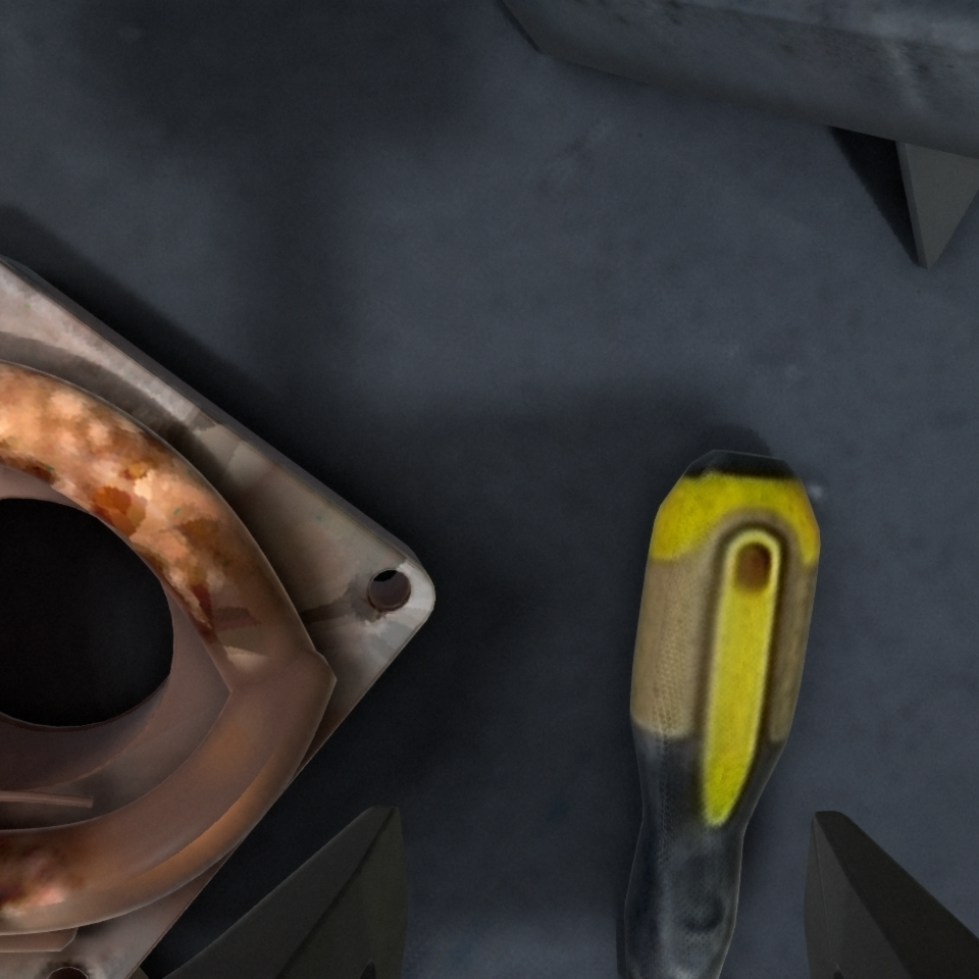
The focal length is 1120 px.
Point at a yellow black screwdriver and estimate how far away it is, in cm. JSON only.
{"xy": [717, 693], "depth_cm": 17.1}
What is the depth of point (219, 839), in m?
0.134
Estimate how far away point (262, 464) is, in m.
0.149
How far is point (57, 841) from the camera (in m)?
0.132
